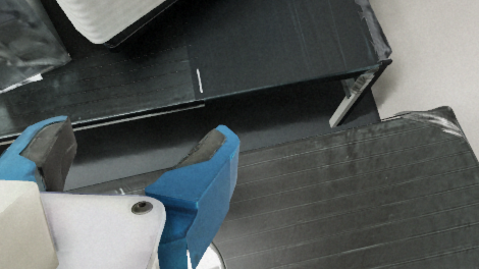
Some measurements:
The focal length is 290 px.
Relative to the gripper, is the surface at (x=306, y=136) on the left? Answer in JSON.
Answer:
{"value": false}
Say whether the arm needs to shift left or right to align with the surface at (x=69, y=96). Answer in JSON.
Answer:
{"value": "left"}
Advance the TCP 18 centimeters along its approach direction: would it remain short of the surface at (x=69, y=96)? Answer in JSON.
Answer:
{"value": false}
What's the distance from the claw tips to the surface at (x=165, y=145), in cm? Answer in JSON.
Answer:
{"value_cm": 25.3}
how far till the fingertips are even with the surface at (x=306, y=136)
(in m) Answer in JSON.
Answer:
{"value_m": 0.231}
